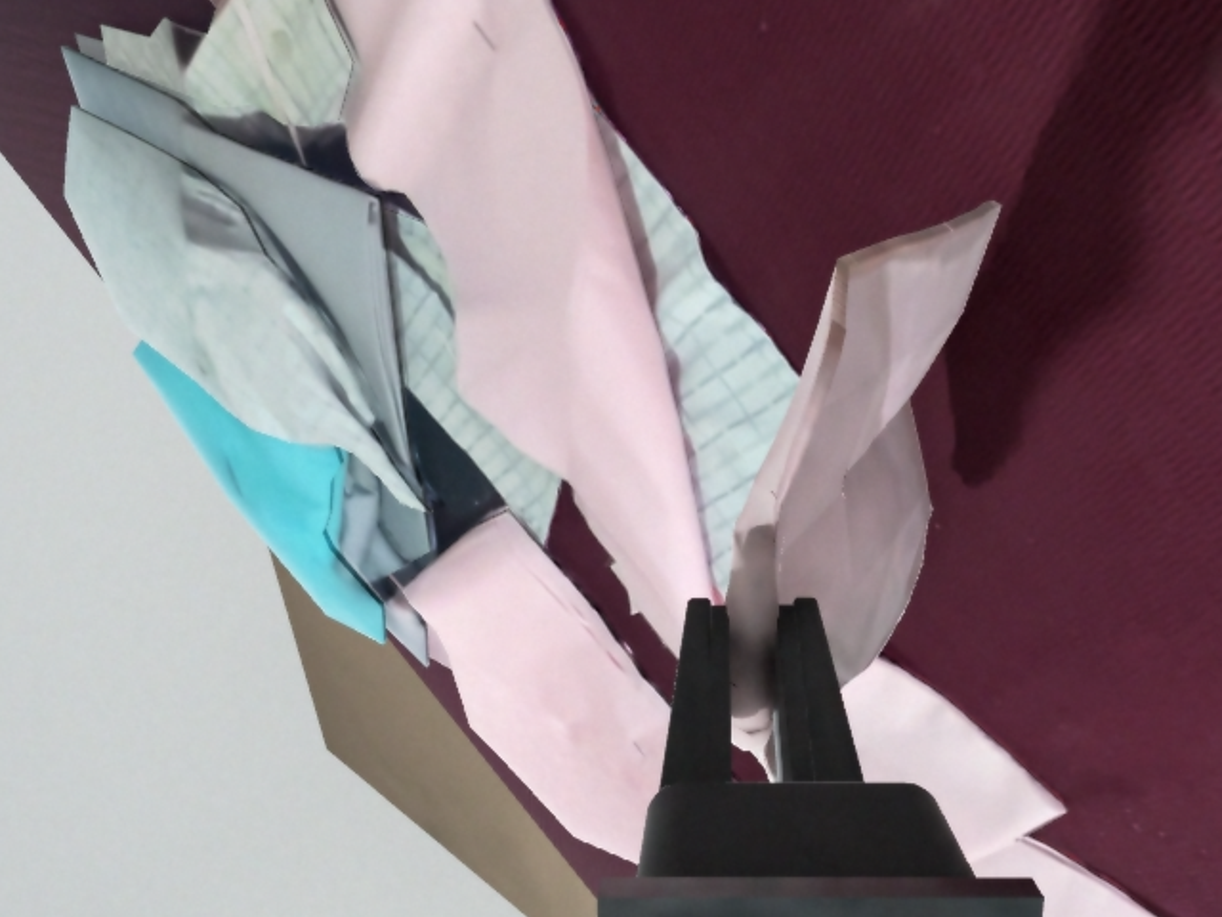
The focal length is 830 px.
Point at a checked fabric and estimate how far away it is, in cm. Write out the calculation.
Pixel: (524, 474)
Opposite edges: (389, 254), (538, 542)
Size in the image = √((538 - 389)² + (542 - 254)²) = 324 px
Physical size ≈ 15.9 cm
Distance from the camera = focal length × physical size / size in the image = 830 × 15.9 / 324 = 40.7 cm
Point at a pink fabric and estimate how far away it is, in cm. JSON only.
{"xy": [524, 688], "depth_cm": 49.8}
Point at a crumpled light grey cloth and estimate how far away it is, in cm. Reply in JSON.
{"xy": [268, 331], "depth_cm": 43.0}
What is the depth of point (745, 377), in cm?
31.2
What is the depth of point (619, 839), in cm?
53.3
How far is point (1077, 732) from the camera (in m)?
0.308
